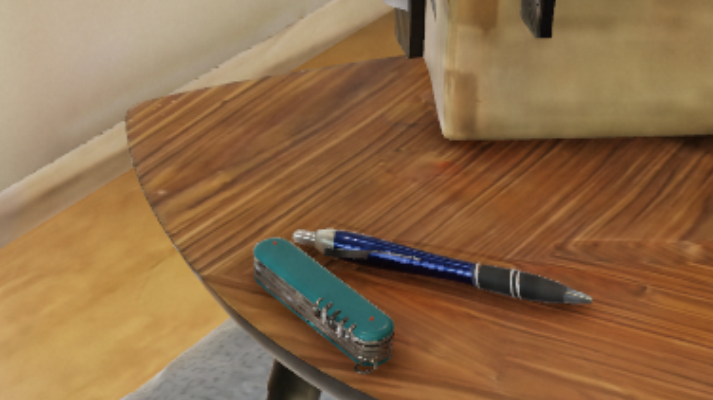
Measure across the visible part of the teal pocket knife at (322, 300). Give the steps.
Physical span ≈ 2.4 cm
Opposite edges: (305, 321), (341, 280)
Span in pixels = √((341 − 305)² + (321 − 280)²) = 55 px
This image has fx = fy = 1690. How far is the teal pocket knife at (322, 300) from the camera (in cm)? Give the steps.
Distance from the camera = focal length × physical span ÷ span in pixels = 1690 × 2.4 ÷ 55 = 73.7 cm
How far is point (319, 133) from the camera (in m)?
0.885
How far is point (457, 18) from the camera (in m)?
0.836
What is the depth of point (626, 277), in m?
0.769
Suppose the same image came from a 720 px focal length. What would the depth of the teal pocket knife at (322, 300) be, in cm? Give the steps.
Distance from the camera = focal length × physical span ÷ span in pixels = 720 × 2.4 ÷ 55 = 31.4 cm
